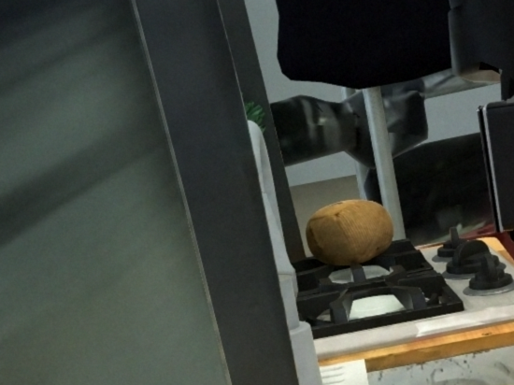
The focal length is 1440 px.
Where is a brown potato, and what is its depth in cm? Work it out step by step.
Pixel: (355, 235)
Edge pixels: (306, 240), (392, 223)
Size in the image = √((392 − 306)² + (240 − 223)²) = 88 px
Physical size ≈ 8.3 cm
Distance = focal length × physical size / size in the image = 1440 × 8.3 / 88 = 135.8 cm
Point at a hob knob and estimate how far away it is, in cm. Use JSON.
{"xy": [487, 275], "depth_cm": 123.6}
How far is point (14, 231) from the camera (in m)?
0.432
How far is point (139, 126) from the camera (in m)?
0.429
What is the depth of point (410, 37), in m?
1.951
